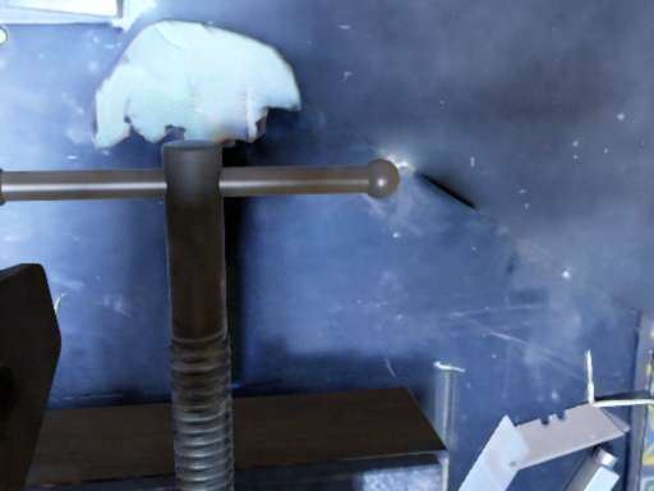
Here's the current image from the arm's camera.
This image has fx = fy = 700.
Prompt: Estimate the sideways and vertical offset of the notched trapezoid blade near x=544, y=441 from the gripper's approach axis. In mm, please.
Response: 76 to the right, 144 down

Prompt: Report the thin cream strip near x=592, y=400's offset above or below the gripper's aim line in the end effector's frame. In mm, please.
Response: 129 down

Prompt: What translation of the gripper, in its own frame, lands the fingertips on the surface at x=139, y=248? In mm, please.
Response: 66 to the left, 59 down, 112 forward

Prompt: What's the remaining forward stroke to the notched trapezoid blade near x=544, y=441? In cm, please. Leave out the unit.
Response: 11.1

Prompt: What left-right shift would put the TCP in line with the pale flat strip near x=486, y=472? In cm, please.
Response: 5.3 to the right

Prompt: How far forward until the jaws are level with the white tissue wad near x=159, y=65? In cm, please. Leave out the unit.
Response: 11.7

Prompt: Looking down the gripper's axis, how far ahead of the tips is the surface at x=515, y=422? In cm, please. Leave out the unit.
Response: 11.3

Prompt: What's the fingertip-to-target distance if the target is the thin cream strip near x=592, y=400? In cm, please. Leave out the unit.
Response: 19.7

